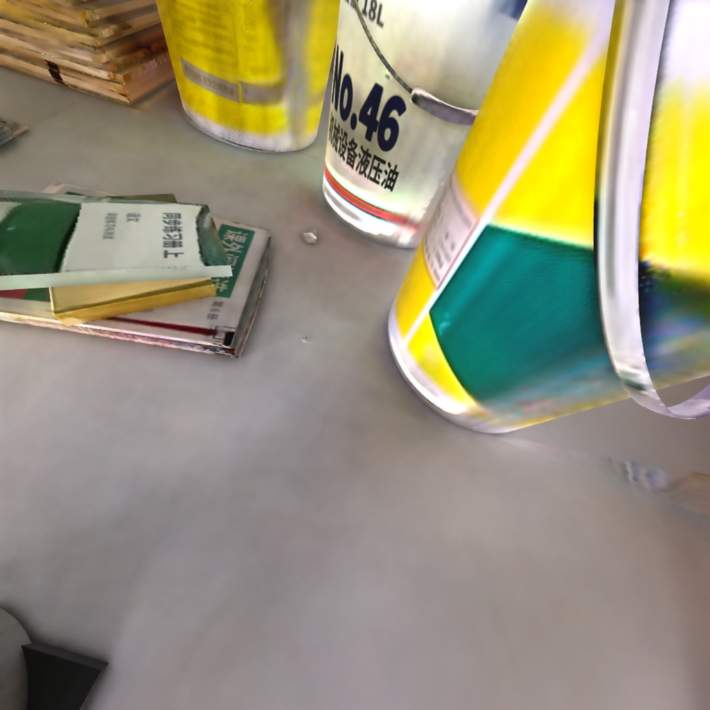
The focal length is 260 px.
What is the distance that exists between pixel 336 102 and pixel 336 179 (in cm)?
9.1

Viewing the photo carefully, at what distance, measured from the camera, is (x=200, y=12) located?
1.191 ft

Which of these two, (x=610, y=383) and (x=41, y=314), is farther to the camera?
(x=41, y=314)

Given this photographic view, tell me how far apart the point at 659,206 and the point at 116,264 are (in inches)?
15.37

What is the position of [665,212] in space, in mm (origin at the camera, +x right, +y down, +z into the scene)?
(135, -62, 114)

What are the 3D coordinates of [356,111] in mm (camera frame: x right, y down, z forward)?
(2, -315, 340)

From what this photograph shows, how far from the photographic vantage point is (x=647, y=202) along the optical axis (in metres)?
0.116

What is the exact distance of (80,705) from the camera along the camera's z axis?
0.160 meters

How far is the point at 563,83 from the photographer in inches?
4.92

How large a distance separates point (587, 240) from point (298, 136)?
585 millimetres

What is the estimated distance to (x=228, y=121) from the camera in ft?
1.531

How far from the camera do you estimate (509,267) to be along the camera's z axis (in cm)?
17.4

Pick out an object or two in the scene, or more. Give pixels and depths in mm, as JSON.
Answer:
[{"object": "magazine", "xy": [218, 317], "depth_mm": 295}]

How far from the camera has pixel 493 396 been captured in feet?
0.835

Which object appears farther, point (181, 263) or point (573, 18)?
point (181, 263)

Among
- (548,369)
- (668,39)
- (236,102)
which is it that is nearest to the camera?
(668,39)

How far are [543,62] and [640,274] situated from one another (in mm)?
118

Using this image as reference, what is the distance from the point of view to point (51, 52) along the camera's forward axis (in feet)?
1.365
